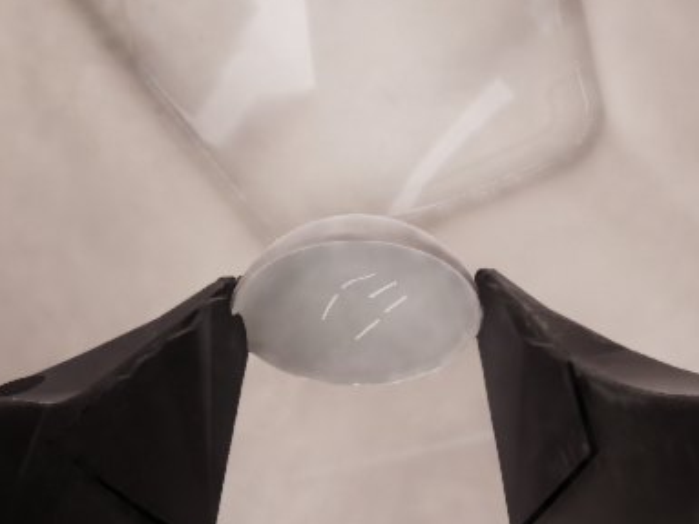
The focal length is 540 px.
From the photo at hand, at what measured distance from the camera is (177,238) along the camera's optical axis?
0.785 ft

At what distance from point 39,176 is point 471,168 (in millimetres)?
182

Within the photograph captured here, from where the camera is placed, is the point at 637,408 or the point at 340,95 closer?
the point at 637,408

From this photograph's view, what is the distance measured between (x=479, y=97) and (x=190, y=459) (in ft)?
0.638

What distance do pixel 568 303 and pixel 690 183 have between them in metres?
0.063

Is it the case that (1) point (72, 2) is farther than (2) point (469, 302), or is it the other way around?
(1) point (72, 2)

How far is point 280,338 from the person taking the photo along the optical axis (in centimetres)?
15.7

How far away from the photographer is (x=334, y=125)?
0.835 feet

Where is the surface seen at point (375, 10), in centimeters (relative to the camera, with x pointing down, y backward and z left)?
(-10.4, -22.0, -1.1)

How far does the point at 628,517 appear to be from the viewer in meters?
0.066

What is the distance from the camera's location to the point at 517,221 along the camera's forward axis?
24.9 cm

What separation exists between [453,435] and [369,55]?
0.524ft

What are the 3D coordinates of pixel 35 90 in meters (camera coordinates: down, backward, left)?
(-0.060, -0.197, 0.110)

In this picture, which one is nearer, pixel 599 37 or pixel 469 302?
pixel 469 302

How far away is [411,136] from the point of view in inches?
10.05

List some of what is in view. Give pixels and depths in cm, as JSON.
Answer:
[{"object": "small white dish", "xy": [369, 282], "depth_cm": 16.1}]

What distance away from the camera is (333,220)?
0.125m

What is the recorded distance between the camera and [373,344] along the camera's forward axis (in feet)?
0.543
